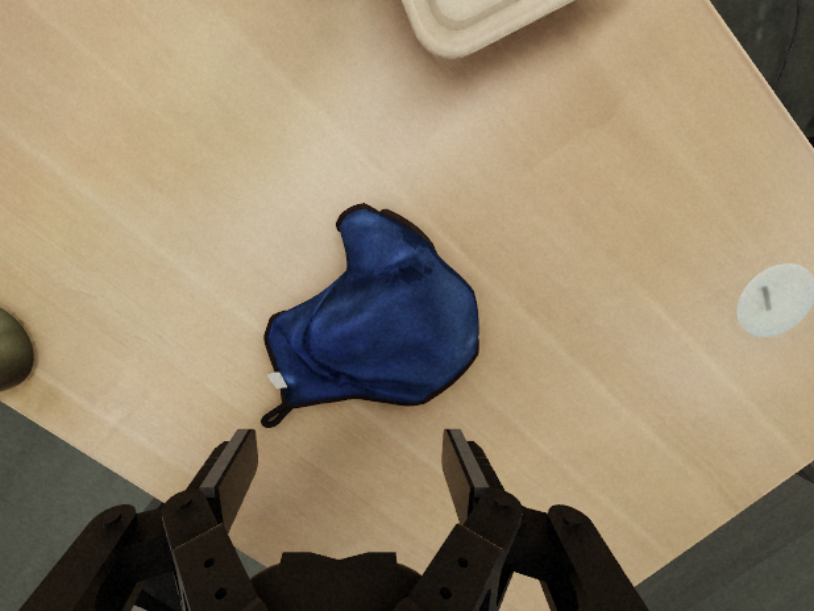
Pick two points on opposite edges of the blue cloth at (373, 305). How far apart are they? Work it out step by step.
Real span: about 18.0 cm
Opposite edges: (267, 322), (473, 291)
Apparent span = sqrt((473 - 267)^2 + (322 - 291)^2) = 208 px
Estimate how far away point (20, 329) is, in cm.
31.3
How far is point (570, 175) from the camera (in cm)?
28.6
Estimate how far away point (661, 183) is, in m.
0.287
